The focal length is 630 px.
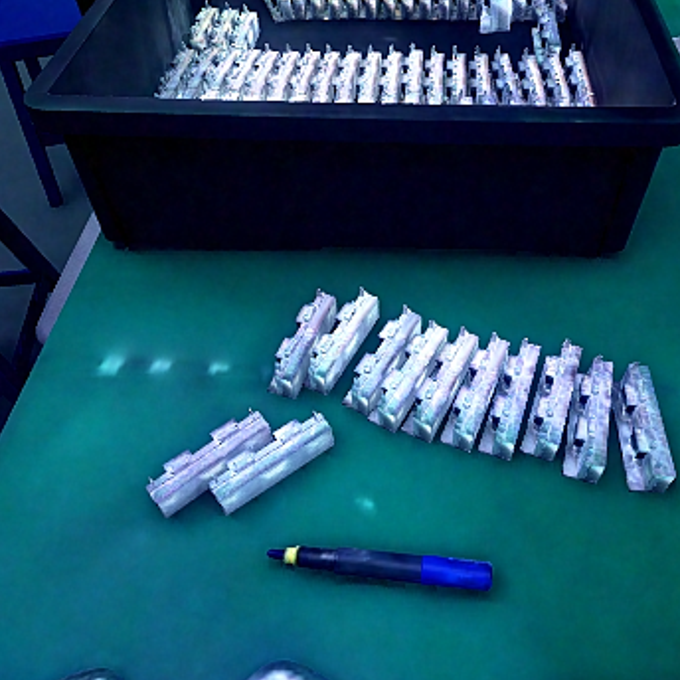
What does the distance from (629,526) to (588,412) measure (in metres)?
0.078

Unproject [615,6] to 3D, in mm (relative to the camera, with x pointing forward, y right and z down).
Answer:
(584, 269, -325)

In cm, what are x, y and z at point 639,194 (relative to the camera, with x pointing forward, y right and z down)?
(49.0, 24.3, -11.8)

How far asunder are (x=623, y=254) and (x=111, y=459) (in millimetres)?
460

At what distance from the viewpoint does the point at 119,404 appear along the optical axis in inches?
19.46

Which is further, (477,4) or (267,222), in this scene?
(477,4)

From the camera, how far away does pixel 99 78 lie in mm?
567

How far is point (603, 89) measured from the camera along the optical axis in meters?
0.616

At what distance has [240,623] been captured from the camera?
390 millimetres

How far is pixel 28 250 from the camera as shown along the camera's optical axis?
1299 millimetres

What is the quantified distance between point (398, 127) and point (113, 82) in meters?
0.309

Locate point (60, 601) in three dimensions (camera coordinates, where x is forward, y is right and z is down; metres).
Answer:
(0.408, -0.173, 0.162)

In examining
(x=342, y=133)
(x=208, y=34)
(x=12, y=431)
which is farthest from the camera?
(x=208, y=34)

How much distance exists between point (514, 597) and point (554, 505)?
0.068 metres

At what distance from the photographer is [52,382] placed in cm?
51.2

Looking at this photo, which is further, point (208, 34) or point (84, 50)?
point (208, 34)

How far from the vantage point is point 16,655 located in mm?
391

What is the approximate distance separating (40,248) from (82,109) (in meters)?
1.386

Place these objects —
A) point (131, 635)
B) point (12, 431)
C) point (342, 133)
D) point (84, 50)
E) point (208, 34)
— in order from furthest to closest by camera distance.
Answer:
1. point (208, 34)
2. point (84, 50)
3. point (12, 431)
4. point (342, 133)
5. point (131, 635)

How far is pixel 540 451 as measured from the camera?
1.415 feet

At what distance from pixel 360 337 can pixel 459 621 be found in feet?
0.718

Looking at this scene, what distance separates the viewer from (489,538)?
1.337 feet

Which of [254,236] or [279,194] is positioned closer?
[279,194]
